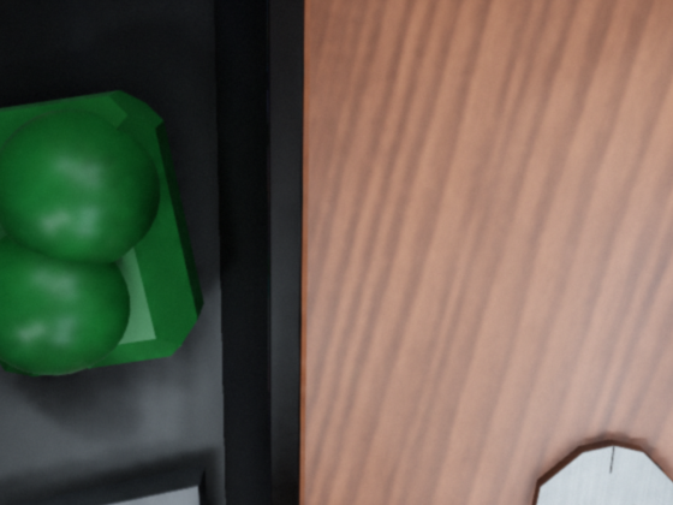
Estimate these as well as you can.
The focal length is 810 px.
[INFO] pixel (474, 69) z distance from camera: 0.180 m
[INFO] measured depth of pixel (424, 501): 0.214 m
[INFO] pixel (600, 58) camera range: 0.179 m
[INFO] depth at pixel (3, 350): 0.083 m
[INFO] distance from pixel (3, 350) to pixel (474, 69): 0.126 m
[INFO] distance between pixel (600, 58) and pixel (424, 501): 0.119 m
